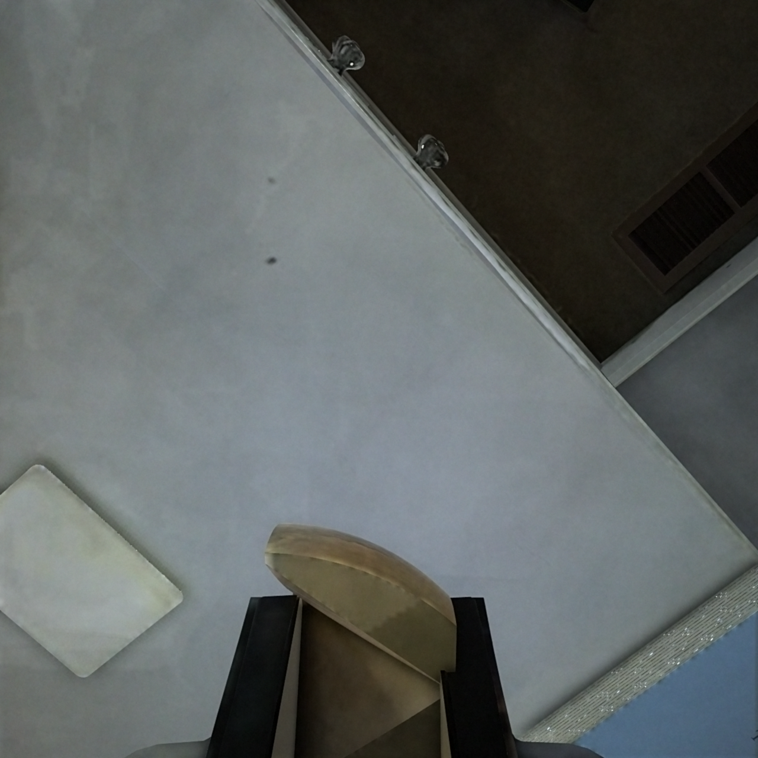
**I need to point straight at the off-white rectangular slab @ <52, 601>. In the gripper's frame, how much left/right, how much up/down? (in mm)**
Left 83 mm and down 43 mm

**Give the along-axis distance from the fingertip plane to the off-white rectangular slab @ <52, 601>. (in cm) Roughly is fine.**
~8 cm

